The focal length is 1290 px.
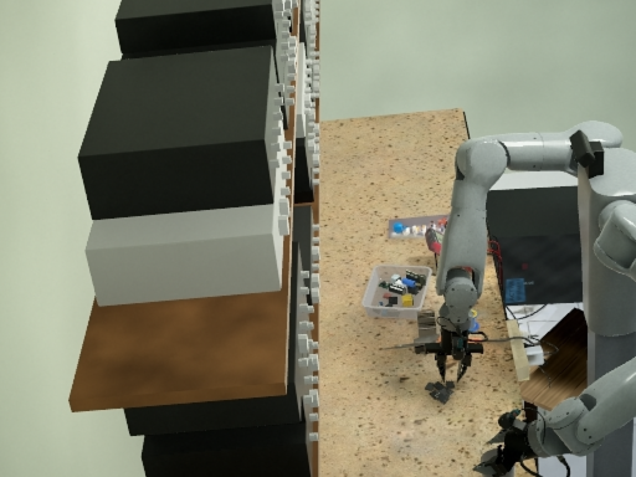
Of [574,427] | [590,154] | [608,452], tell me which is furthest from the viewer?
[608,452]

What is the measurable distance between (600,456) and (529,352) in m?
0.319

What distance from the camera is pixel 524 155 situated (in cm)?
302.2

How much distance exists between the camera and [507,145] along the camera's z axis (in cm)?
301.7

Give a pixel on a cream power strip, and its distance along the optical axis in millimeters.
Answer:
[523,367], 3238 millimeters

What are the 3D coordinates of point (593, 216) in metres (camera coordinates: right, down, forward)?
(0.611, -0.048, 2.861)

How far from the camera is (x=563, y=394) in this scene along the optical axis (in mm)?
3606

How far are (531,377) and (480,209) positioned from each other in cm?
84.1

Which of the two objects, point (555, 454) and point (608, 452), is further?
point (608, 452)

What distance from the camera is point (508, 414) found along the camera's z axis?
102.24 inches

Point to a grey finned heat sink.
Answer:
[425, 333]

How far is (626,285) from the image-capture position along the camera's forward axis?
2.969m

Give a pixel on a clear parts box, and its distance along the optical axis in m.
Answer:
(377, 297), 3.536 m

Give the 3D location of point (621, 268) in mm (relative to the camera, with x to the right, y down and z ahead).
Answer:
(642, 64, 2727)

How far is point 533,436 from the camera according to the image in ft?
8.360

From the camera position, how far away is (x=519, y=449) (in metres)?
2.582

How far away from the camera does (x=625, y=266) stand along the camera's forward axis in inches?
107.68

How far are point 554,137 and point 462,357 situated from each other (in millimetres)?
564

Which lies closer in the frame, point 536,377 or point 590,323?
point 590,323
